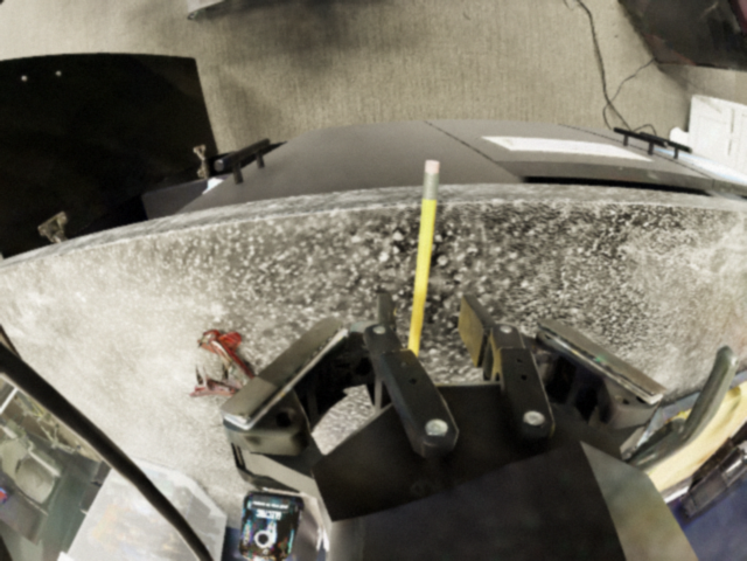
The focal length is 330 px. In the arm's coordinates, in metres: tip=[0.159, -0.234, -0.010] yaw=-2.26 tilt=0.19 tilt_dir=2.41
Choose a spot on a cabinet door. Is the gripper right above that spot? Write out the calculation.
Cabinet door: at (505, 145)
Spot straight below the gripper: (421, 288)
Gap right in the picture: about 0.151 m
Gap up in the picture: about 0.052 m
Picture right, in the arm's axes = (cos(yaw), sin(yaw)) = (cos(-2.26), sin(-2.26)) = (-0.636, -0.772)
Picture up, in the arm's axes = (-sin(yaw), cos(yaw)) = (0.772, -0.636)
Move = gap right * picture right + gap up * picture up = 0.151 * (-0.636, -0.772) + 0.052 * (0.772, -0.636) = (-0.056, -0.150) m
New position = tip + move = (0.159, -0.234) + (-0.056, -0.150) = (0.103, -0.384) m
Length of the move = sqrt((-0.056)^2 + (-0.150)^2) = 0.160 m
Lined up (within 0.02 m)? 0.160 >= 0.02, so no
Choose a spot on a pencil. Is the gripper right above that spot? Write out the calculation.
Pencil: at (428, 226)
Spot straight below the gripper: (421, 288)
Gap right in the picture: about 0.001 m
Gap up in the picture: about 0.038 m
Picture right, in the arm's axes = (cos(yaw), sin(yaw)) = (cos(-2.26), sin(-2.26)) = (-0.636, -0.772)
Picture up, in the arm's axes = (-sin(yaw), cos(yaw)) = (0.772, -0.636)
Move = gap right * picture right + gap up * picture up = 0.001 * (-0.636, -0.772) + 0.038 * (0.772, -0.636) = (0.029, -0.025) m
New position = tip + move = (0.159, -0.234) + (0.029, -0.025) = (0.188, -0.259) m
Length of the move = sqrt(0.029^2 + (-0.025)^2) = 0.038 m
Lined up (within 0.02 m)? 0.038 >= 0.02, so no
